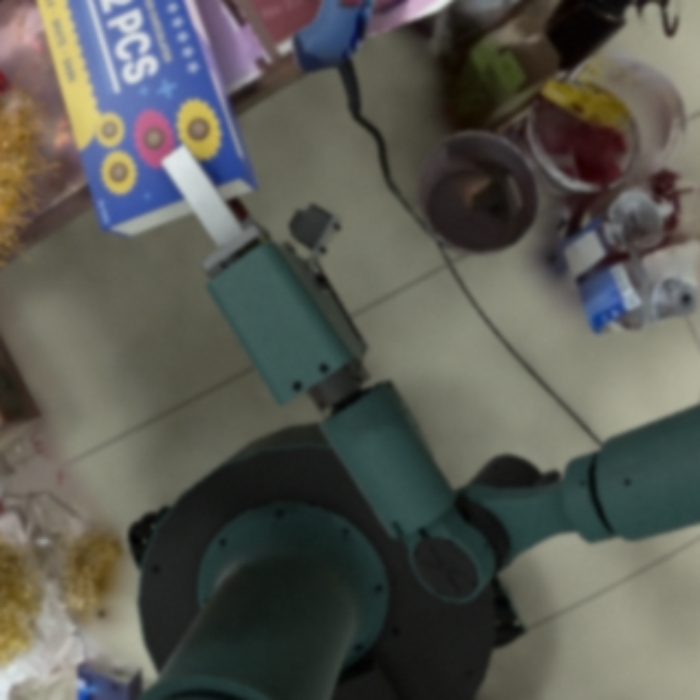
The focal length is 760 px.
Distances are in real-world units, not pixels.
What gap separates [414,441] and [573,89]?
2.401 ft

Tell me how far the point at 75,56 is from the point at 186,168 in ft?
0.38

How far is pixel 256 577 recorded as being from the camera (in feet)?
2.53

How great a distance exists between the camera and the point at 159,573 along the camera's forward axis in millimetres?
963

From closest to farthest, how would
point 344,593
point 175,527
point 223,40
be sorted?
point 223,40
point 344,593
point 175,527

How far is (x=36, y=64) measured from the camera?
1.564 ft

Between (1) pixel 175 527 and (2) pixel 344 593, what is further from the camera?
(1) pixel 175 527

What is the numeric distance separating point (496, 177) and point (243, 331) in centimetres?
86.6

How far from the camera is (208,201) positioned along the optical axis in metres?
0.41

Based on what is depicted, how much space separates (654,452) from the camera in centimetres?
35.7

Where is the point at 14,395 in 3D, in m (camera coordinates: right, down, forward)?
(-0.566, 0.079, 1.188)

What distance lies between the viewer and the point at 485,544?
43.2 cm

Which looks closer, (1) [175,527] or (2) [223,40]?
(2) [223,40]

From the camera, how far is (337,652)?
28.90 inches

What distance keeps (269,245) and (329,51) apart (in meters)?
0.14

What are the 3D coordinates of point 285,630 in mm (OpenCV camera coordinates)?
(-54, 258, 661)

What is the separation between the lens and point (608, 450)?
38.4 cm
